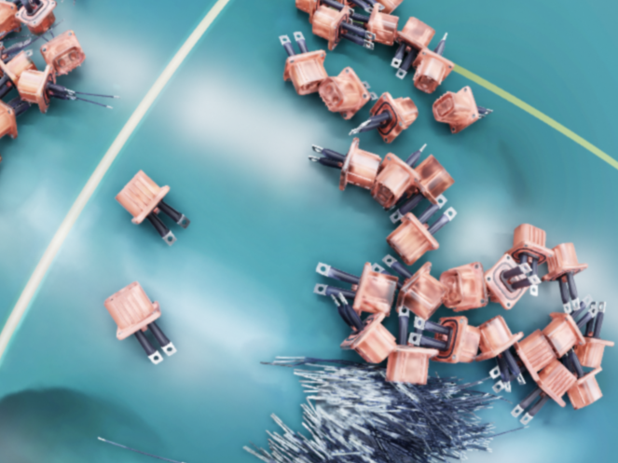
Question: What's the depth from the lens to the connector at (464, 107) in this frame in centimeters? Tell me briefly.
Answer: I'd say 40.4cm.

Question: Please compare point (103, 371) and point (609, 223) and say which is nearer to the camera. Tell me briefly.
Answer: Point (103, 371) is nearer.

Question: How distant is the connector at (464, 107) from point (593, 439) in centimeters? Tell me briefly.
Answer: Straight line: 38.1cm.

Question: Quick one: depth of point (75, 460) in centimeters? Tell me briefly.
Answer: The camera is 30.3cm from point (75, 460).

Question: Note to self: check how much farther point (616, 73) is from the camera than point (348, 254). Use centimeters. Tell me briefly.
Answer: Point (616, 73) is farther by 13.6cm.

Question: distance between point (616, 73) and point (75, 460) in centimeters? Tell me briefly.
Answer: approx 80.4cm

